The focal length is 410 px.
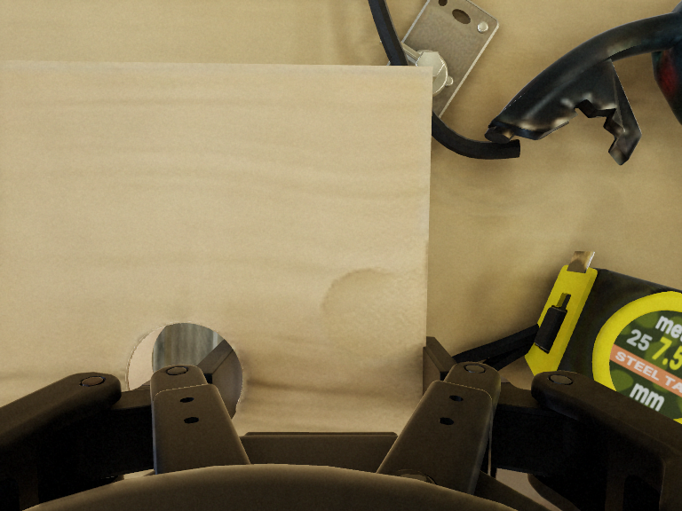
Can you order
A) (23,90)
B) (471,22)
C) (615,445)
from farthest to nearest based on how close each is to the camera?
(471,22) → (23,90) → (615,445)

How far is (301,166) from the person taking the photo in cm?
13.0

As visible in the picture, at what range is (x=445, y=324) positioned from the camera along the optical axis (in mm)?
206

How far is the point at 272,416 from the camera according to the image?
136 mm

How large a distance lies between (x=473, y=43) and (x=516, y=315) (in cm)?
13.2

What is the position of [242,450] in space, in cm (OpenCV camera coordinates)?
(-1.4, 2.8, 6.0)

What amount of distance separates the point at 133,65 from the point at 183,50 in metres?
0.081

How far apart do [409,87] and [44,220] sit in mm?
121

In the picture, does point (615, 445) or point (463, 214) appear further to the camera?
point (463, 214)

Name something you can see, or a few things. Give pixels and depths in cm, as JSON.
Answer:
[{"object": "black drill cord", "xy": [462, 148], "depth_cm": 17.0}, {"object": "dark blue corded drill", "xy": [567, 89], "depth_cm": 15.4}]

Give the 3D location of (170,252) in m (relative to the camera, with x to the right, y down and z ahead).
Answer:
(-0.054, -0.001, 0.131)

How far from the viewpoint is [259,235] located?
0.131 metres

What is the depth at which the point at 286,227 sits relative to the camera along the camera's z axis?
0.430 feet

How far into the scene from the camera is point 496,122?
6.10 inches

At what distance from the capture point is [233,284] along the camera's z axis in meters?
0.132

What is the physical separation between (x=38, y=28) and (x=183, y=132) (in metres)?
0.135

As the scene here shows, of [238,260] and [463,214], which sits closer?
[238,260]

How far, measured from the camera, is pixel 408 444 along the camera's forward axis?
61 mm
